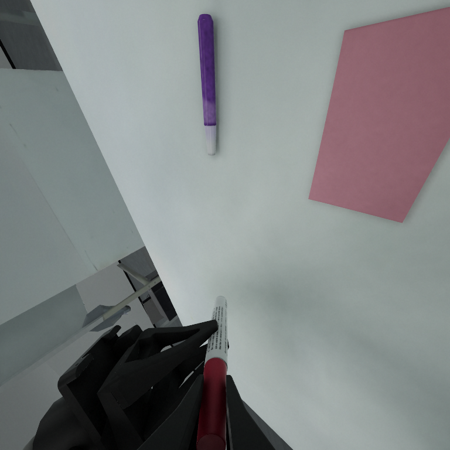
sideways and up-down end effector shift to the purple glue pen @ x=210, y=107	0.011 m left, 0.224 m up
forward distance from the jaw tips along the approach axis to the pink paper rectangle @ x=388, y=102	0.024 m
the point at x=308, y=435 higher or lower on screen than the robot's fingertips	lower
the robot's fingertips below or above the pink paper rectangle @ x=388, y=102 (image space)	below
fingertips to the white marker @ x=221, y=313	0.074 m
